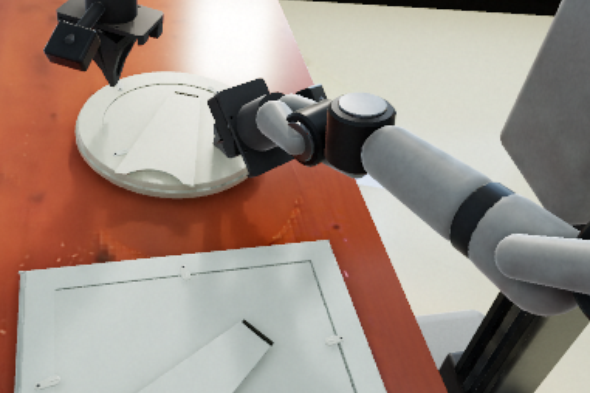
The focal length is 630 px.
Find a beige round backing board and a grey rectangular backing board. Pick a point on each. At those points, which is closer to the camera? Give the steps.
Beige round backing board: pixel (175, 126), depth ≈ 79.0 cm
Grey rectangular backing board: pixel (127, 358), depth ≈ 55.8 cm
Comparison: 55.8 < 79.0
Answer: grey rectangular backing board
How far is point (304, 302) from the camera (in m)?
0.64
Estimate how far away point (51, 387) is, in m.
0.52
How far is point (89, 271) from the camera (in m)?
0.61
